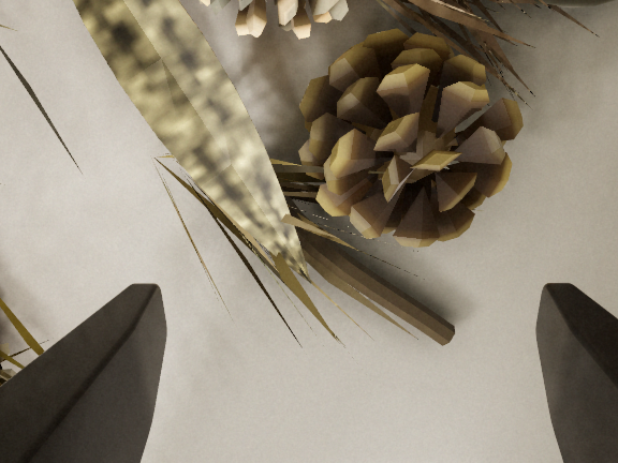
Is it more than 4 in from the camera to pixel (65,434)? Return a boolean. false
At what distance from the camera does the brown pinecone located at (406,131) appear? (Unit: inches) 5.8
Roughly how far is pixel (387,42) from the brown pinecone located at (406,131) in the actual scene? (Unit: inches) 1.0
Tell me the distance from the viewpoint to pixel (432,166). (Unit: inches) 6.0
